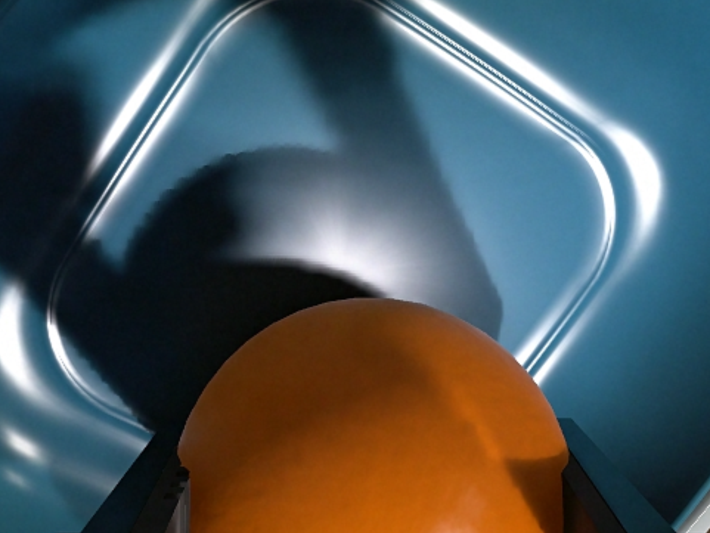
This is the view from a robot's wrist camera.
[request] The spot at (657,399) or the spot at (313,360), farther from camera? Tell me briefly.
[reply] Probably the spot at (657,399).
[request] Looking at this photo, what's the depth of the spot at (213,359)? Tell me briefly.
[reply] Somewhere near 16.8 centimeters.
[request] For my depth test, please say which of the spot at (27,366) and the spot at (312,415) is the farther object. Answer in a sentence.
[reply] The more distant is the spot at (27,366).
